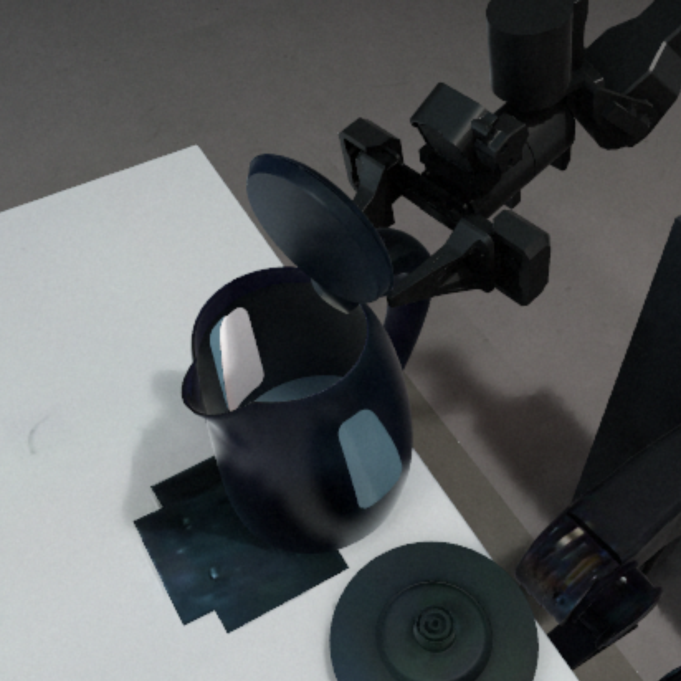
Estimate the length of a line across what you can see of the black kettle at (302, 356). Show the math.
True span ≈ 14.7 cm
Edges: (191, 335), (403, 376)
Apparent span = √((403 − 191)² + (376 − 335)²) = 216 px
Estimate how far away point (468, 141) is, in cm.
52.3
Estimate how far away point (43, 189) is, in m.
2.05
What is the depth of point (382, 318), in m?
1.79
